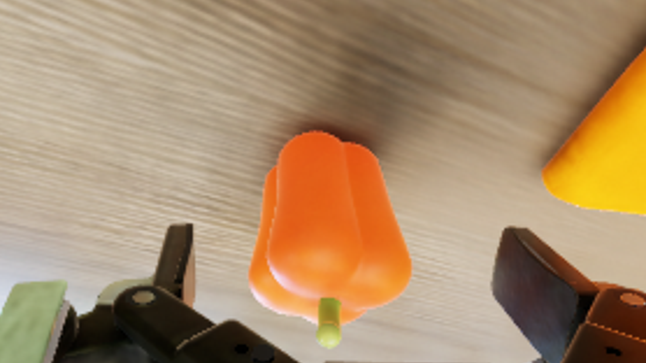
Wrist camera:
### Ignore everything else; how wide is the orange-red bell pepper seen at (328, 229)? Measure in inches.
1.9

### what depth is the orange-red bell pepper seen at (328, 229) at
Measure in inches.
6.2

